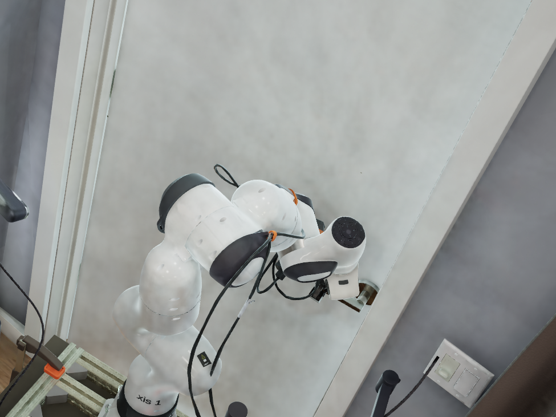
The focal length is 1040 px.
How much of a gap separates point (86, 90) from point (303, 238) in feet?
2.53

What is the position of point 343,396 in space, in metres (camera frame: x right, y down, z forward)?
(0.145, 0.414, 2.314)

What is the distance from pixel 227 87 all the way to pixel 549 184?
0.81 meters

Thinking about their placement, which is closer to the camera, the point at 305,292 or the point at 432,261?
the point at 432,261

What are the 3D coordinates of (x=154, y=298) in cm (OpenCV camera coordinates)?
(-21.3, 15.4, 178.9)

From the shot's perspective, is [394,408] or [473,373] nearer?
[394,408]

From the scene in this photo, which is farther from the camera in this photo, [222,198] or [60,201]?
[60,201]

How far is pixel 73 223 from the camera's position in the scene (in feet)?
9.10

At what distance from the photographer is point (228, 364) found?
9.488 ft

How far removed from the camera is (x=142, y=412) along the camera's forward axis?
2109mm

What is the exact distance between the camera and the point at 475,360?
204.3 cm

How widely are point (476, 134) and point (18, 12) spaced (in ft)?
3.58

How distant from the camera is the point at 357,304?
7.894 ft

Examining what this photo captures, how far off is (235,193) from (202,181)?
72 mm

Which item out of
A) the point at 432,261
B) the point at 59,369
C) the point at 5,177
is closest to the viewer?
the point at 432,261

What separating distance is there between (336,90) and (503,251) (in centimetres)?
50.2

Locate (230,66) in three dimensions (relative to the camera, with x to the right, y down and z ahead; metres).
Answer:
(-0.102, -0.305, 2.231)

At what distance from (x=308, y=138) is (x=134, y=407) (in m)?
0.67

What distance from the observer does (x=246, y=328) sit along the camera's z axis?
2.76 meters

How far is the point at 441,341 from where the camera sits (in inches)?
81.67

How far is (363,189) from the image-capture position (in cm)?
226.2

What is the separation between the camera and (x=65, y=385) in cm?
228.1

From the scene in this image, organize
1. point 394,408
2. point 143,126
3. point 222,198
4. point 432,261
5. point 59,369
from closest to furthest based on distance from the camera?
1. point 394,408
2. point 222,198
3. point 432,261
4. point 59,369
5. point 143,126
